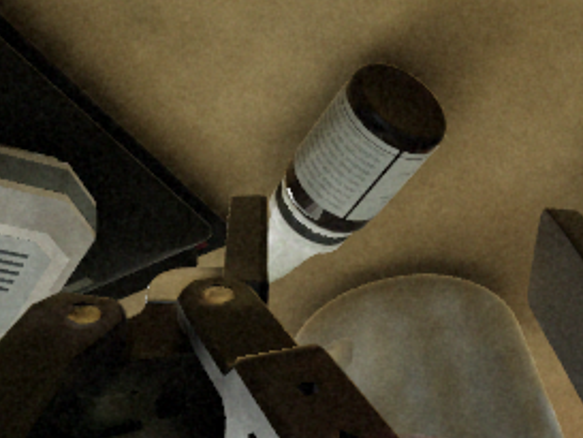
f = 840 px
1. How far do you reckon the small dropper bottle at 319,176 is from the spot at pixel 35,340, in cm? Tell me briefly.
Roughly 10.5 cm.
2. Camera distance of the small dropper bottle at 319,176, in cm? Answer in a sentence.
It's about 20.1 cm away.
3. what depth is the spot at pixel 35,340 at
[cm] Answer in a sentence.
The camera is 10.6 cm from the spot at pixel 35,340.
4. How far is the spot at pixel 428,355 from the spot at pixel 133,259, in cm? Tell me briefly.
Close to 9.2 cm.
